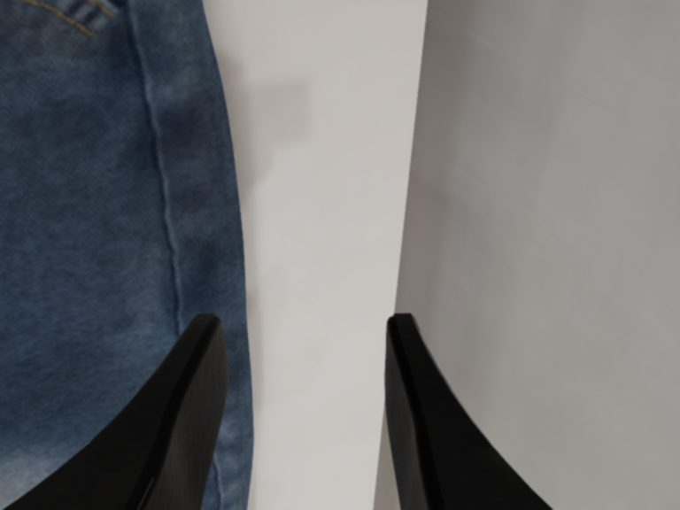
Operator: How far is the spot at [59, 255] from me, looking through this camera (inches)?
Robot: ~6.7 in.
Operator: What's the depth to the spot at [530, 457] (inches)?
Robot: ~14.7 in.
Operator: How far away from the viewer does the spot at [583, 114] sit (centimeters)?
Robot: ~24.5 cm.
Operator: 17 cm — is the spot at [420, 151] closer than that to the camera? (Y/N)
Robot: N.
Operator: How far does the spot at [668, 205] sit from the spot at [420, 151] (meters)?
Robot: ~0.146 m.
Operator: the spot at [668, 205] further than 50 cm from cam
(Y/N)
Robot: N.
